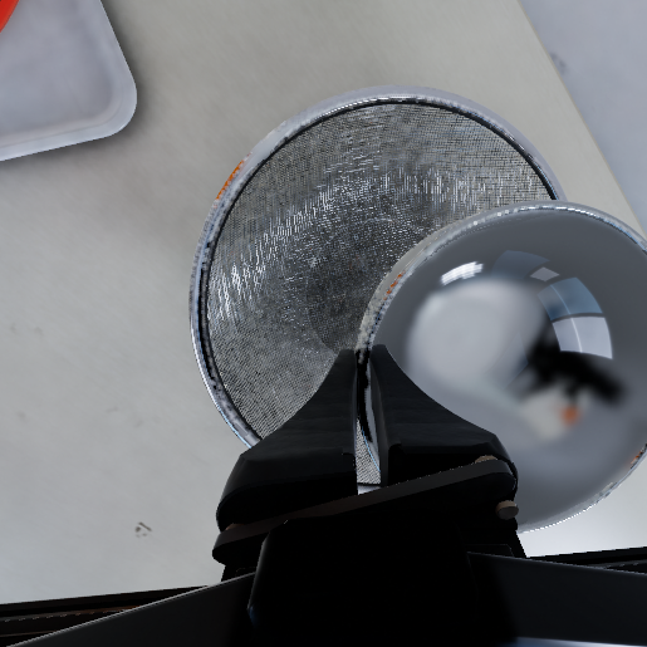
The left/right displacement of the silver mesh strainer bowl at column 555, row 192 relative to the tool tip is 4 in to the right.
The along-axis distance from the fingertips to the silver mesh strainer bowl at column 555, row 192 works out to 3 in.
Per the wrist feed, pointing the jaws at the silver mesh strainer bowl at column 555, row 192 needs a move up.
